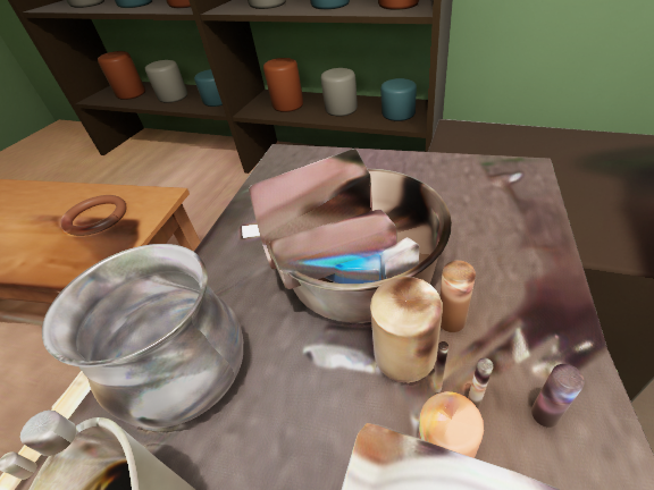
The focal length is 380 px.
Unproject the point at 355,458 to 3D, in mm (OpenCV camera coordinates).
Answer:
(17, 121, 217)

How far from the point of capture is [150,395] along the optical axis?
0.975ft

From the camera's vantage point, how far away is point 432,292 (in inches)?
12.04

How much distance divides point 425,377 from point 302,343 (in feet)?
0.408

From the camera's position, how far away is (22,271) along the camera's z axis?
1.240 metres

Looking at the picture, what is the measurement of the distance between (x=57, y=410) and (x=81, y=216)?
1.205m

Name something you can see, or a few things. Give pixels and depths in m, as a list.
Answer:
- large beige cylinder (408, 340): 0.291 m
- small thin cylinder (442, 352): 0.285 m

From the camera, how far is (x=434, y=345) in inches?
12.30

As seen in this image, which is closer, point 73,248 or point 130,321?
point 130,321

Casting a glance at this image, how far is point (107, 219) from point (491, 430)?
135.2cm

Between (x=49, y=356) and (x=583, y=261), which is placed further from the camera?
(x=49, y=356)

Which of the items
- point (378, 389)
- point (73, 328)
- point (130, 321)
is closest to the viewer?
point (73, 328)

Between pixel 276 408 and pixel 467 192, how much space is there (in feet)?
1.245

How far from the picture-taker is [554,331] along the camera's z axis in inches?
14.04

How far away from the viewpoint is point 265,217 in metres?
0.378

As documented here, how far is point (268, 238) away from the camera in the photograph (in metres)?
0.375

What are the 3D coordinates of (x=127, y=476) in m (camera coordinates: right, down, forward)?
(-0.134, 0.158, 0.277)

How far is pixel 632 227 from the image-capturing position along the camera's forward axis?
2.757 feet
